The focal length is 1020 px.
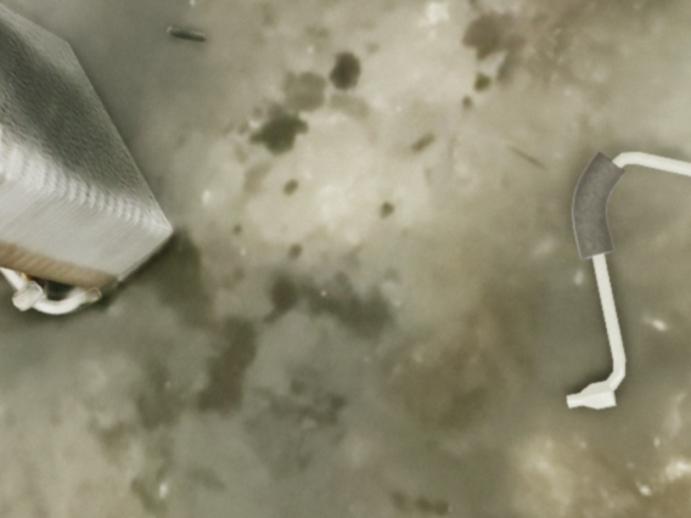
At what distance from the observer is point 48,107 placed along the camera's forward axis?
0.740m

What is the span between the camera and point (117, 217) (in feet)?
2.400

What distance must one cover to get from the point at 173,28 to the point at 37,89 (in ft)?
0.458

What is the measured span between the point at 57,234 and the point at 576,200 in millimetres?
349

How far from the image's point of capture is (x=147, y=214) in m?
0.775

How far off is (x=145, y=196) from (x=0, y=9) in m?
0.174

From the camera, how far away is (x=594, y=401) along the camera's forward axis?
65.2 cm

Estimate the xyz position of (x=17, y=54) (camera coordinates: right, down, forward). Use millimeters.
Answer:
(-234, -147, 757)

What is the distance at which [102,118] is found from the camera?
32.66 inches

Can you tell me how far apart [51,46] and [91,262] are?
0.188 meters

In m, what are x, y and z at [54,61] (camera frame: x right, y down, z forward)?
(-0.225, -0.154, 0.817)

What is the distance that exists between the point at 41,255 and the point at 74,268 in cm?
4.3

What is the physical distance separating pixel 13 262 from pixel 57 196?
0.254 feet

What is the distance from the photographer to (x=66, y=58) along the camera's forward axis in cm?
84.7

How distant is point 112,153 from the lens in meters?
0.795

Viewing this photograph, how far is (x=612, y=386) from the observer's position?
2.139ft

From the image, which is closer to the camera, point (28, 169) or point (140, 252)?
point (28, 169)

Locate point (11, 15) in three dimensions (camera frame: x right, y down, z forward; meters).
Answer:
(-0.252, -0.186, 0.801)

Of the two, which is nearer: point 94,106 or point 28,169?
point 28,169

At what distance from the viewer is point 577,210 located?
66.5 cm
